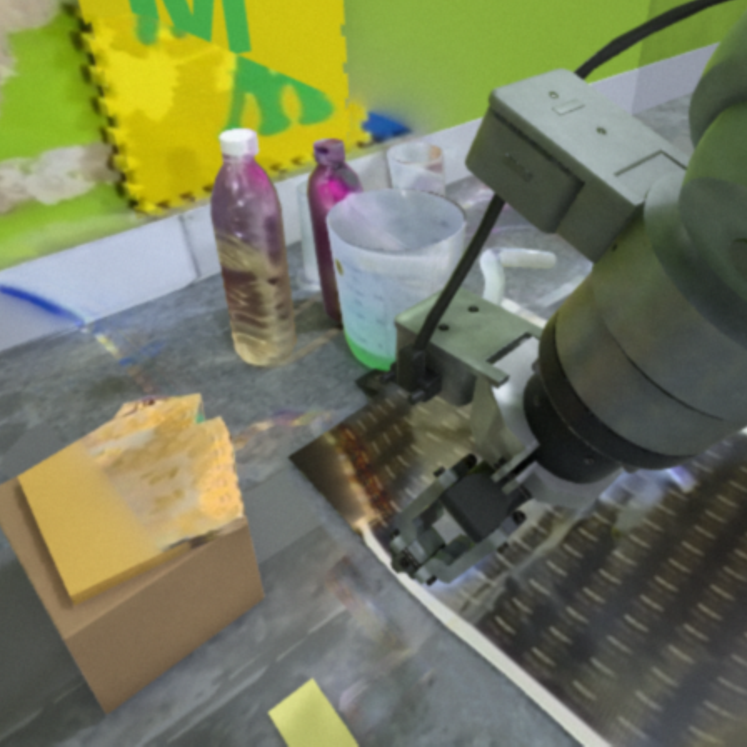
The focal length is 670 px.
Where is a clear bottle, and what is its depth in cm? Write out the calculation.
Location: (259, 292)
Endpoints: (220, 262), (286, 254)
Span in the image = sqrt((286 - 220)^2 + (262 - 254)^2) = 66 px
True span ≈ 5.9 cm
Distance from the camera = focal length * true span / span in the image = 670 * 5.9 / 66 = 59.9 cm
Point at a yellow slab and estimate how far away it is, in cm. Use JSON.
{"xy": [185, 457], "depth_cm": 43.0}
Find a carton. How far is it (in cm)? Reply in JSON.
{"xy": [162, 624], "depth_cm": 38.6}
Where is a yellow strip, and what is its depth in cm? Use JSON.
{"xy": [320, 727], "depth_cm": 37.7}
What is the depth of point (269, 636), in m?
0.426
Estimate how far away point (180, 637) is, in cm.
40.3
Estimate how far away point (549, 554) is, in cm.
46.5
